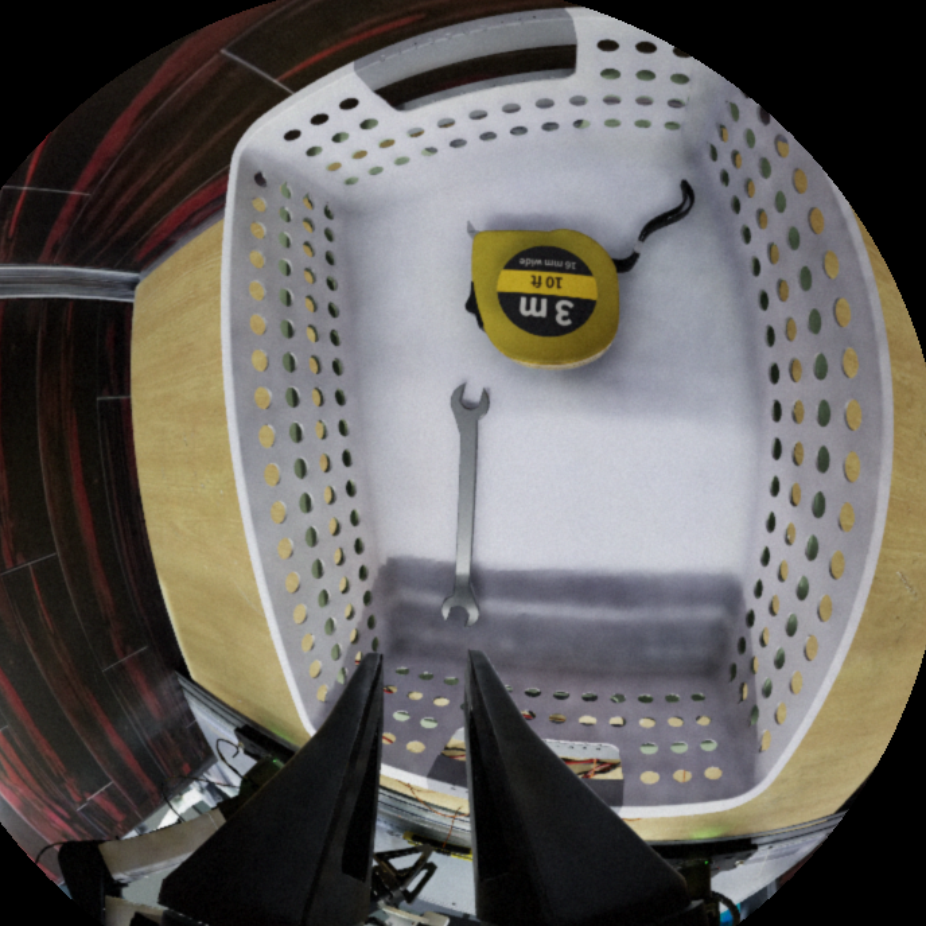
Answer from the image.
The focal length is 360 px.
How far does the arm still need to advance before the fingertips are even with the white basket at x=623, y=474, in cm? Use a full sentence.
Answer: Only counting the approach direction, the white basket at x=623, y=474 is forward of the fingertip plane by 7 centimeters.
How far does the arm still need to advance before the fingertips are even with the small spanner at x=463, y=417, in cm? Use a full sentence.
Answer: Only counting the approach direction, the small spanner at x=463, y=417 is forward of the fingertip plane by 10 centimeters.
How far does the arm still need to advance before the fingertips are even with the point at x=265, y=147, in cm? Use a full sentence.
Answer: Only counting the approach direction, the point at x=265, y=147 is forward of the fingertip plane by 9 centimeters.
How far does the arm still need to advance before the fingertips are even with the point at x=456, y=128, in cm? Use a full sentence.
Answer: Only counting the approach direction, the point at x=456, y=128 is forward of the fingertip plane by 10 centimeters.
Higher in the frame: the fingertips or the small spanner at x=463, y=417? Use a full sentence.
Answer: In the frame, the small spanner at x=463, y=417 appears higher than the fingertips.
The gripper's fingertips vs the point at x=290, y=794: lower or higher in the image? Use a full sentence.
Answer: The gripper's fingertips are higher in the image.
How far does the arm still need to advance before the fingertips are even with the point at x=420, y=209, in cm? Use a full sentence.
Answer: Only counting the approach direction, the point at x=420, y=209 is forward of the fingertip plane by 14 centimeters.
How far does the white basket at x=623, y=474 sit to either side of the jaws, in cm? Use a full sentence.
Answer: I need to move sideways to line up with the white basket at x=623, y=474, and the move is 9 centimeters to the right.
